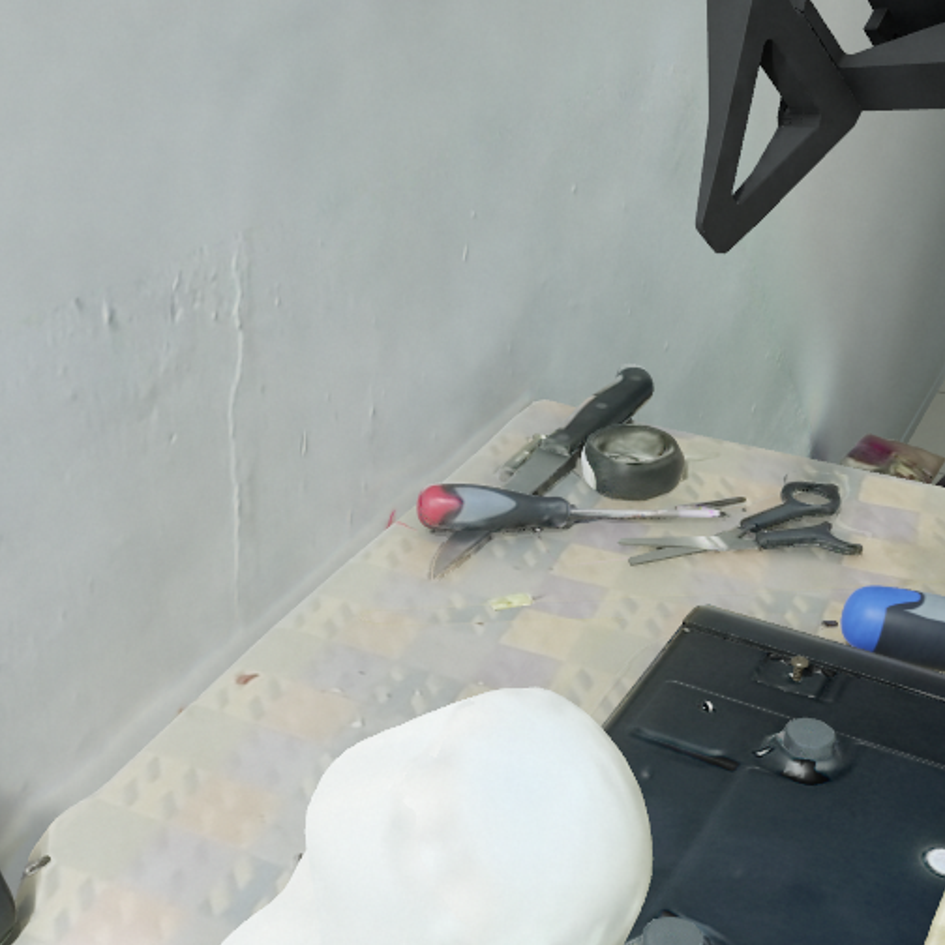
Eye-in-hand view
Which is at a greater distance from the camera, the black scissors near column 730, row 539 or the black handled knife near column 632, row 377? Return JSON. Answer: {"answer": "black handled knife"}
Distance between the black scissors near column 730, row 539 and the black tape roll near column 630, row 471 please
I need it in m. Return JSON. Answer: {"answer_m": 0.055}
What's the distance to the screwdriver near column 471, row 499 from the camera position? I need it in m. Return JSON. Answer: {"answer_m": 0.563}
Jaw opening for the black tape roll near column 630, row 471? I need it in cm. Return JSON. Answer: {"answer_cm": 4.6}
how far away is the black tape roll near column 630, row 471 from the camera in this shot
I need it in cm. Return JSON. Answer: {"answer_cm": 59.3}
